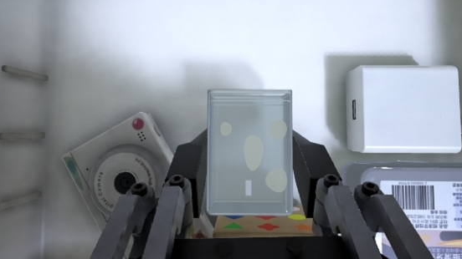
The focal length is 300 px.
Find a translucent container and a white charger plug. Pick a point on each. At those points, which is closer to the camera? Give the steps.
Translucent container: pixel (236, 178), depth ≈ 15.1 cm
White charger plug: pixel (421, 116), depth ≈ 17.3 cm
Comparison: 15.1 < 17.3
Answer: translucent container
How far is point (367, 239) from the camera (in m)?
0.08
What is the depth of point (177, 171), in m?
0.12
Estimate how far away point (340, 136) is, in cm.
20.1
